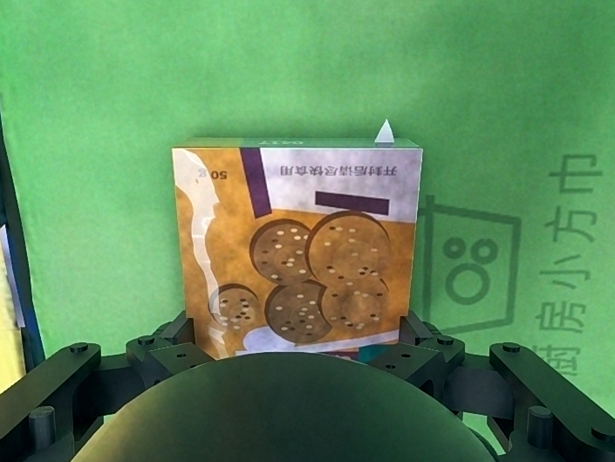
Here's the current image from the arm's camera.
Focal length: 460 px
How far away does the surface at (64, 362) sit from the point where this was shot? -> 12.8 centimeters
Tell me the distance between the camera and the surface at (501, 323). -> 20.7 centimeters
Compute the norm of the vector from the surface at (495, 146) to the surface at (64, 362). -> 16.6 centimeters
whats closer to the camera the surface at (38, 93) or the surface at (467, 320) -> The surface at (38, 93)
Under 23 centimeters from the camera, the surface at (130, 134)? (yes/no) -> Yes
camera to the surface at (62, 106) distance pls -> 17.5 centimeters
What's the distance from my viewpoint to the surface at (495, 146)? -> 18.1 centimeters
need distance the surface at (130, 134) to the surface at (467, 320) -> 16.3 centimeters
